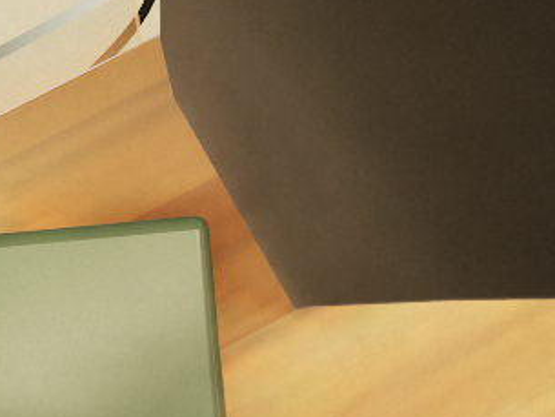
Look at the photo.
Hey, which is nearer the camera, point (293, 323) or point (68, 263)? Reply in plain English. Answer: The nearer one is point (68, 263).
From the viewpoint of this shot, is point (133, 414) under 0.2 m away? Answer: yes
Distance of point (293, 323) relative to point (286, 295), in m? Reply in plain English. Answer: My estimate is 0.005 m.
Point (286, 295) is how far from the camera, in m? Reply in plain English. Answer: I'd say 0.143 m.
